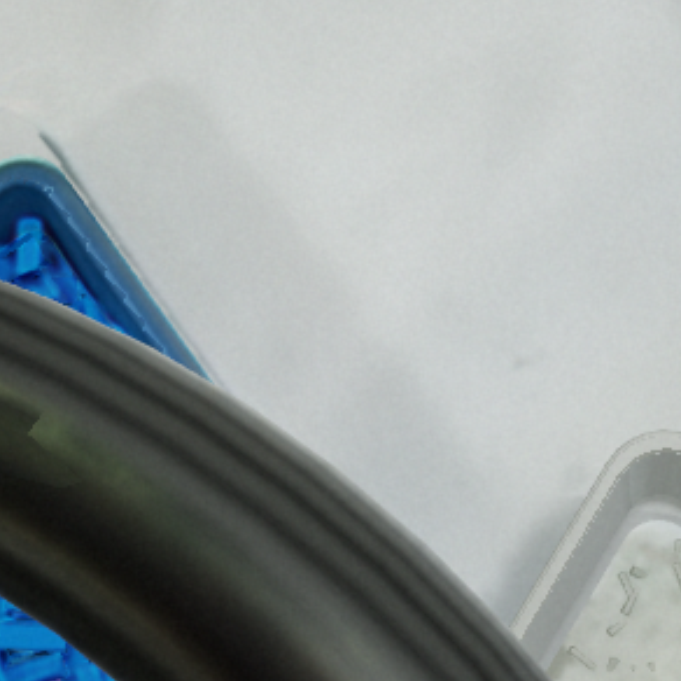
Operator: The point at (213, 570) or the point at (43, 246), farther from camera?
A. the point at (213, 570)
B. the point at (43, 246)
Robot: B
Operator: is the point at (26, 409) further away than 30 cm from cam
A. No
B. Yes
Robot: A
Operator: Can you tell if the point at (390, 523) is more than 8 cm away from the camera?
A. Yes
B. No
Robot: A
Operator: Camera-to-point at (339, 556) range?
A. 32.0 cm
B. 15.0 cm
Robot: B
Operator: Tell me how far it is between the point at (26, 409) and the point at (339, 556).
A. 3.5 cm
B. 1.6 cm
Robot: A
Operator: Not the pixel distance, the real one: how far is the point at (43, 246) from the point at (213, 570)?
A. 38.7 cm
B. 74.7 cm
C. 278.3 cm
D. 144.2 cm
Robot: A
